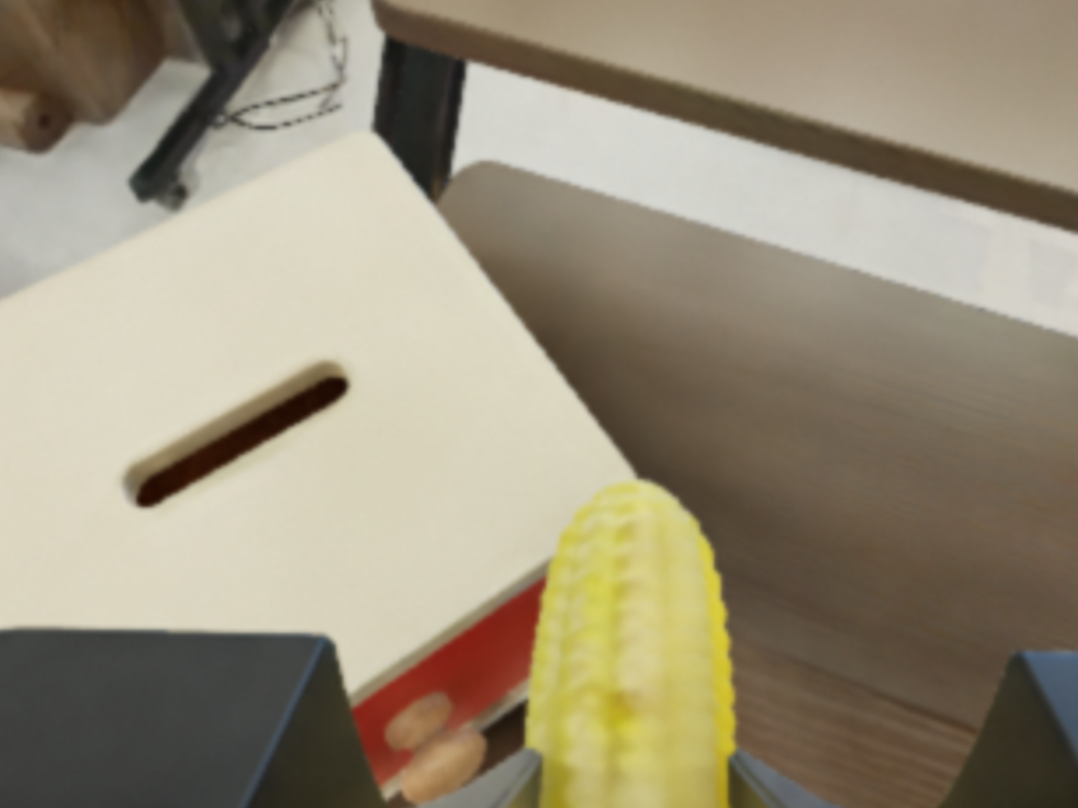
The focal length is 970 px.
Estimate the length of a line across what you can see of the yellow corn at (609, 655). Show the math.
Physical size ≈ 3.0 cm
Edge pixels: (532, 655), (728, 655)
Size in the image = 728 − 532 = 196 px
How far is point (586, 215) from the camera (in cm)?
42.8
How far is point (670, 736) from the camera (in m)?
0.138
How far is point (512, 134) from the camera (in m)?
1.406
